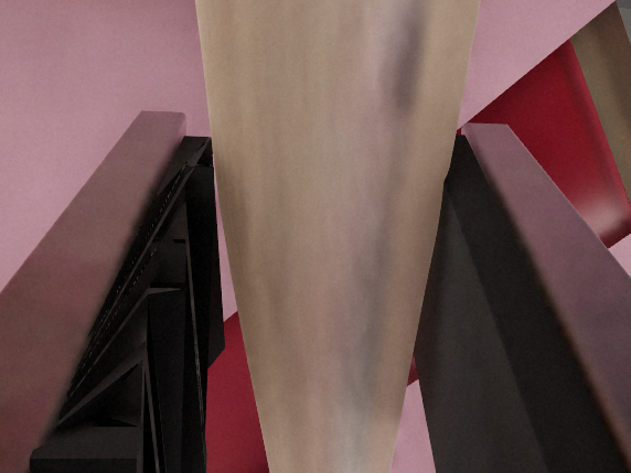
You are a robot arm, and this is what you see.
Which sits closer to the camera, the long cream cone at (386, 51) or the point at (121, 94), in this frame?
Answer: the long cream cone at (386, 51)
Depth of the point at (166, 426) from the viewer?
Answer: 2.2 inches
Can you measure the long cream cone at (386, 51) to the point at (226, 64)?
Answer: 0.5 inches
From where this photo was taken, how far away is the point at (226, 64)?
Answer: 2.7 inches
